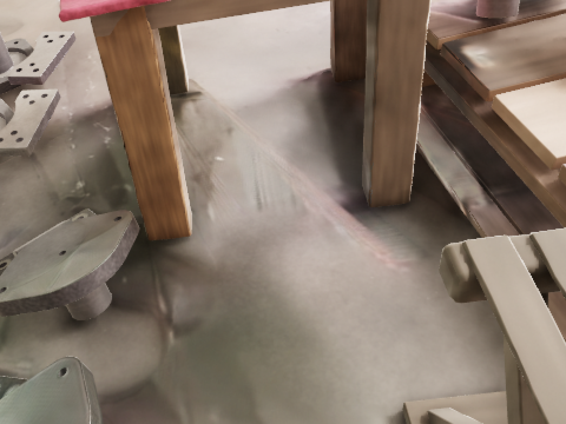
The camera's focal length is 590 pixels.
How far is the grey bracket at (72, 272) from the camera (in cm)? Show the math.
True span ≈ 16.3 cm
Endpoints: (1, 315), (137, 234)
Span in pixels = √((137 - 1)² + (315 - 234)²) = 158 px
Depth = focal length × true span / span in pixels = 590 × 16.3 / 158 = 60.9 cm
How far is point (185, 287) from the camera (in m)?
0.683
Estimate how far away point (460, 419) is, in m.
0.467
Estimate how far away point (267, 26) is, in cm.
107.2
